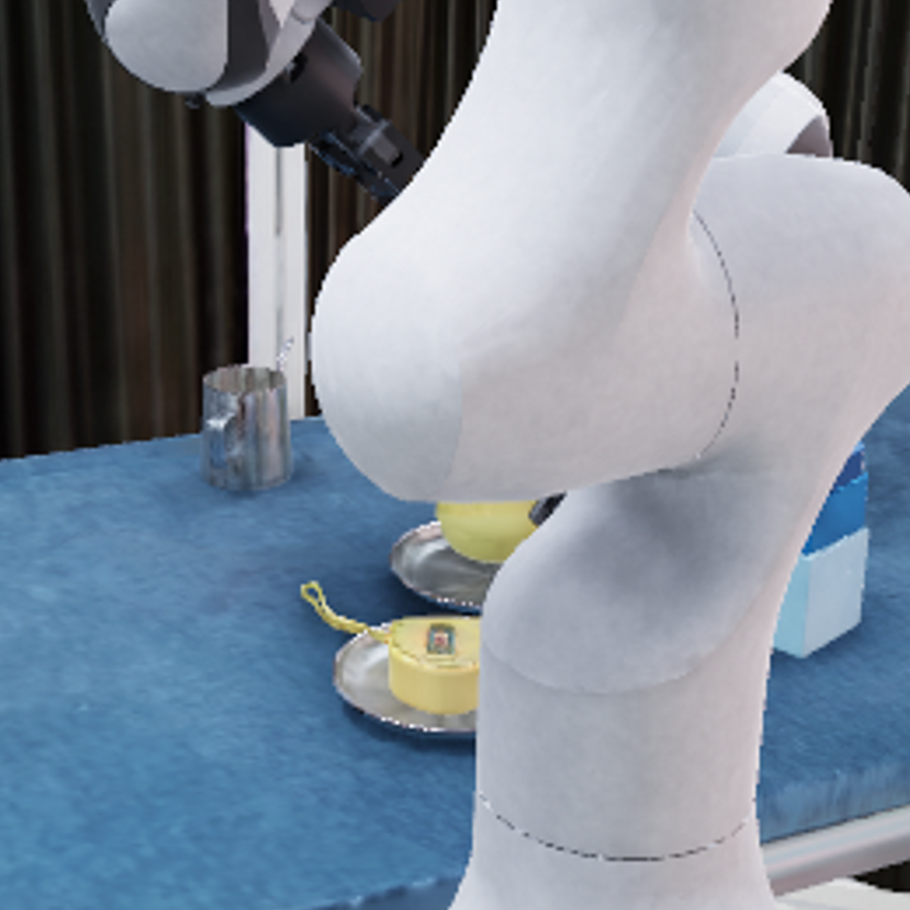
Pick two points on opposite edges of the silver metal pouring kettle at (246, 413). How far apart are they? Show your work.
Actual span ≈ 6.3 cm
Edges: (203, 413), (289, 413)
Apparent span = 289 - 203 = 86 px
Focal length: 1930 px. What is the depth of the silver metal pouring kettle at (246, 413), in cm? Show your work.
Depth = focal length · actual span / apparent span = 1930 · 6.3 / 86 = 141.4 cm
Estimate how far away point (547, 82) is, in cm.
63.4
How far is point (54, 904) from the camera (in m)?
0.941
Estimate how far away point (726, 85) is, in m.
0.625
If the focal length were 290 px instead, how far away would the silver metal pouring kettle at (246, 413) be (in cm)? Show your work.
Depth = focal length · actual span / apparent span = 290 · 6.3 / 86 = 21.2 cm
